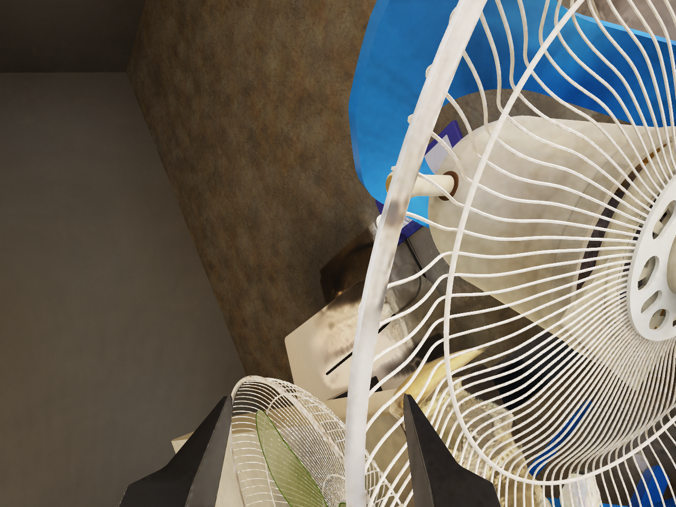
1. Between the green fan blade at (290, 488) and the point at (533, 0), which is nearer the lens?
The point at (533, 0)
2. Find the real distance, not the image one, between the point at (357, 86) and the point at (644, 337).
29.3 centimeters
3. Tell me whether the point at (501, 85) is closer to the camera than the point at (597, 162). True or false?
False
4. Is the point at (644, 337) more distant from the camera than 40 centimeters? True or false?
False
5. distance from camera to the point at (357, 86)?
43.8 centimeters
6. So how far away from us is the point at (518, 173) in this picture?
25.7 centimeters
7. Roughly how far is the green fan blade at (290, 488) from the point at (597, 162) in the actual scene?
56.8 centimeters
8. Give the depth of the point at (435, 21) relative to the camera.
40.6 centimeters
